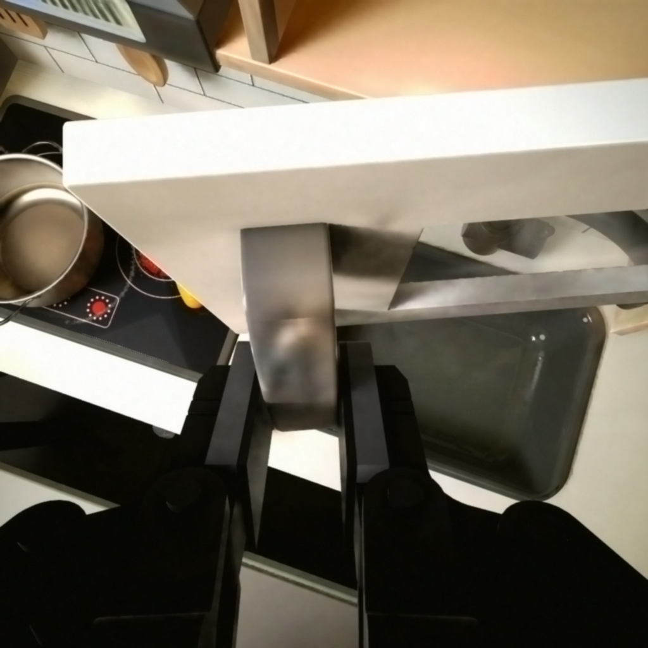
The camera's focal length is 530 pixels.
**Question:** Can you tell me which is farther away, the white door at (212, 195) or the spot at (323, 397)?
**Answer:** the spot at (323, 397)

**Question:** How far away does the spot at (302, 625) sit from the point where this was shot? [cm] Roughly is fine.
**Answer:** 52cm

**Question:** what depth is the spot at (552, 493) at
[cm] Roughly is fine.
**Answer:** 42cm

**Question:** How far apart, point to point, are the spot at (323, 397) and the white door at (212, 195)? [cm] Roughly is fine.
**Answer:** 4cm

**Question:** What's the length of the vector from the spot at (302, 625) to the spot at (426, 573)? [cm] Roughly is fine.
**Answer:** 53cm

